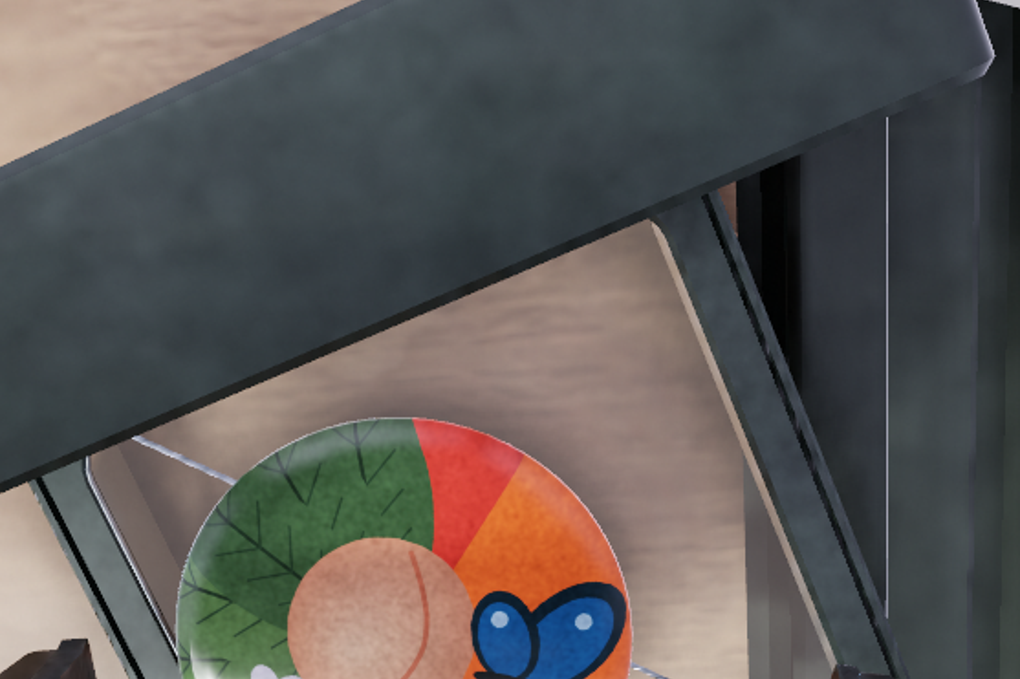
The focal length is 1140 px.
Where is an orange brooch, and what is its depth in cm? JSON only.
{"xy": [379, 571], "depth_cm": 10.5}
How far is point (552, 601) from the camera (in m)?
0.105
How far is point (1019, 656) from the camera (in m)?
0.168
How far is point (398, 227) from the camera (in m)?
0.037
